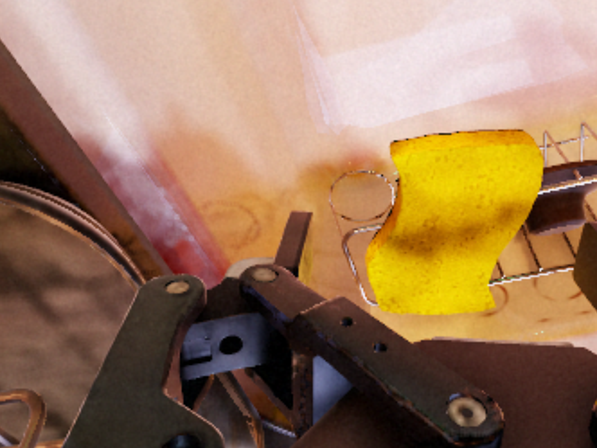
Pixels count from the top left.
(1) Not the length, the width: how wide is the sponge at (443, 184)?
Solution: About 6.7cm.
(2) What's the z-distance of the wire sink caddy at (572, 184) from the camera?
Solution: About 25.9cm.
